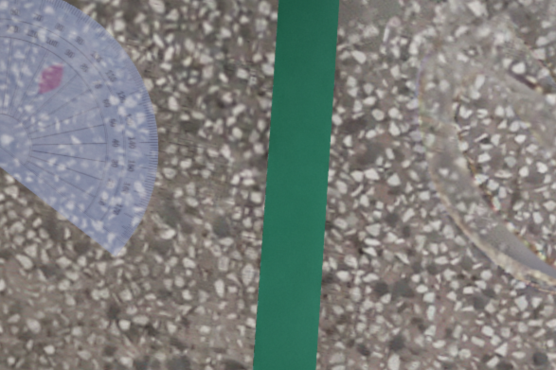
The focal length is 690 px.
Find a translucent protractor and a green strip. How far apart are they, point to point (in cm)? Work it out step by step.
Translucent protractor: at (58, 129), depth ~ 21.6 cm
Green strip: at (300, 23), depth ~ 17.7 cm
Difference in the image plane ~ 8.2 cm
Depth difference = 21.6 - 17.7 = 3.9 cm
Distance = sqrt(difference in the image plane**2 + depth difference**2) = sqrt(8.2**2 + 3.9**2) = 9.1 cm
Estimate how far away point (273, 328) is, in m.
0.171
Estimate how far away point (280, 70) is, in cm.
17.6
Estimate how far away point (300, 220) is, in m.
0.175
